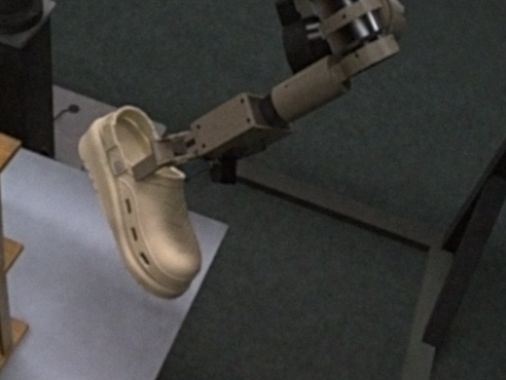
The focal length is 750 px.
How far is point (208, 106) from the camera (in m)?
2.303
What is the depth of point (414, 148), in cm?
229.1
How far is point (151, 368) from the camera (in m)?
1.055
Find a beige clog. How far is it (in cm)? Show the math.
Pixel: (160, 252)
Endpoints: (111, 113), (183, 294)
Size in the image = √((183 − 111)² + (294 − 113)²) = 195 px
True size ≈ 24.6 cm
Depth = focal length × true size / size in the image = 750 × 24.6 / 195 = 94.6 cm
